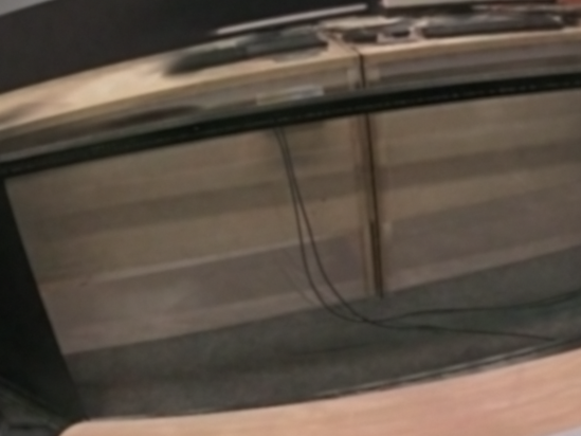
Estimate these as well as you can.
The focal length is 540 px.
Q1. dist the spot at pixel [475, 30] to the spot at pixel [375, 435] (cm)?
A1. 130

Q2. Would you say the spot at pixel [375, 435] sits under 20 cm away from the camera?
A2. no

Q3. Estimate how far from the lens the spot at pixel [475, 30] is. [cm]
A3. 140

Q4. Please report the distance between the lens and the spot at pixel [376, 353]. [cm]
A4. 144

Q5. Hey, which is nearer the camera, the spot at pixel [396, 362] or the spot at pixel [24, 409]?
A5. spot at pixel [24, 409]

